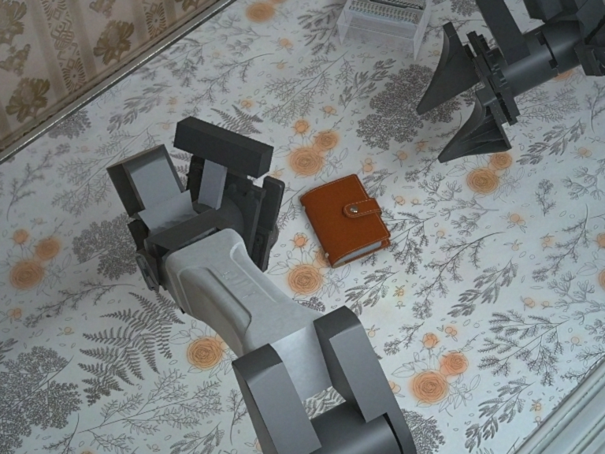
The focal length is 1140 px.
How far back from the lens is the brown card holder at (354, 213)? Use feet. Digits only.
4.4
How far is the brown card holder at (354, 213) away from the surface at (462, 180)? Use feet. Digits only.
0.5
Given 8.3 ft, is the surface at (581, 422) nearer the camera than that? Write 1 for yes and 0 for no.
1
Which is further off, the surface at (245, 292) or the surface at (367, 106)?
surface at (367, 106)
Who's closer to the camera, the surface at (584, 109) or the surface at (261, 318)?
surface at (261, 318)
